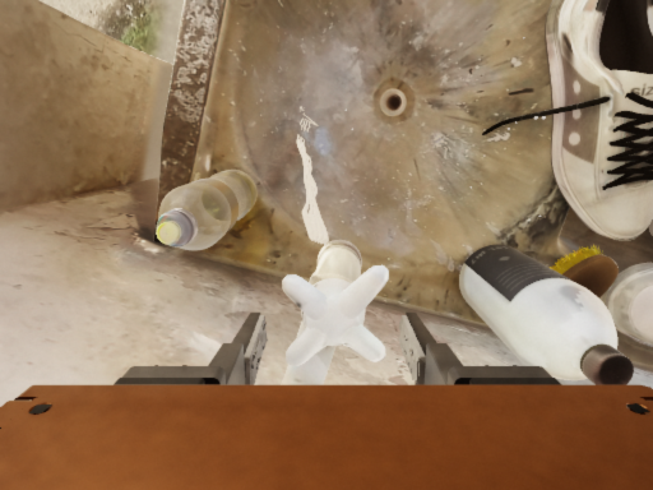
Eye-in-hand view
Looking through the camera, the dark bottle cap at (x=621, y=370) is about 13.3 inches away.
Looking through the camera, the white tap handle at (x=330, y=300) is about 7.6 inches away.
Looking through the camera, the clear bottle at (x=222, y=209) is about 14.0 inches away.
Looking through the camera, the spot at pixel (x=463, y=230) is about 24.0 inches away.
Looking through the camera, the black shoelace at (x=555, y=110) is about 19.7 inches away.
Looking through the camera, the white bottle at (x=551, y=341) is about 14.8 inches away.
